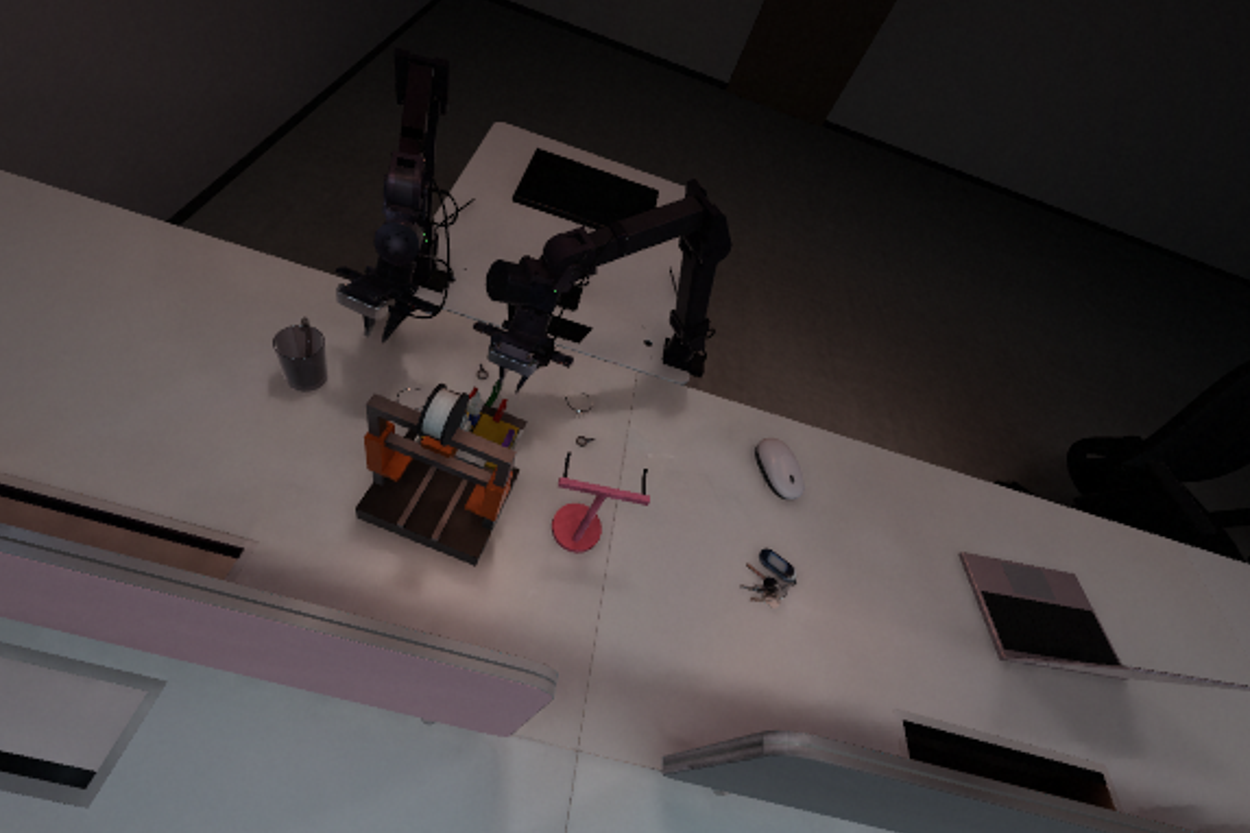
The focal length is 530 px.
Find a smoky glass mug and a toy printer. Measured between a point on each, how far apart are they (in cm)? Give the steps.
Smoky glass mug: pixel (308, 376), depth ≈ 88.9 cm
Toy printer: pixel (443, 500), depth ≈ 83.2 cm
Gap across the image ≈ 31.0 cm
Depth gap = 88.9 − 83.2 = 5.7 cm
Straight-line distance = √(gap across the image² + depth gap²) = √(31.0² + 5.7²) = 31.5 cm
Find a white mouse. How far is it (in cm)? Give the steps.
Pixel: (786, 487)
Edges: (765, 438), (795, 498)
Apparent size = √((795 − 765)² + (498 − 438)²) = 67 px
Physical size ≈ 13.1 cm
Distance = focal length × physical size ÷ apparent size = 530 × 13.1 ÷ 67 = 103.6 cm
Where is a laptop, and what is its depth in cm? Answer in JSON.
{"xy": [1056, 616], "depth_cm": 104.3}
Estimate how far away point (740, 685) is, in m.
0.813
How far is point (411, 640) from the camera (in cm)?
43.2
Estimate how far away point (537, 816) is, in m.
0.653
